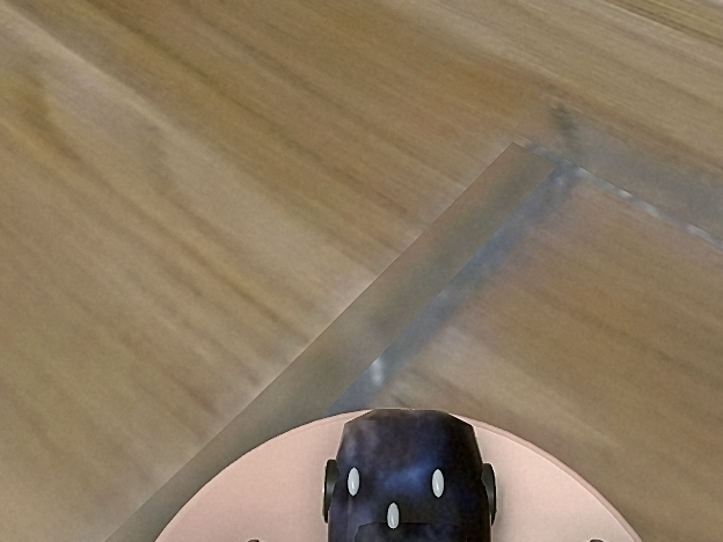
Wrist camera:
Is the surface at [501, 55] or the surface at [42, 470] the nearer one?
the surface at [42, 470]
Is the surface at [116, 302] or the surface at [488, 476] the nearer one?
the surface at [488, 476]
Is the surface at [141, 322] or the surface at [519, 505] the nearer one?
the surface at [519, 505]
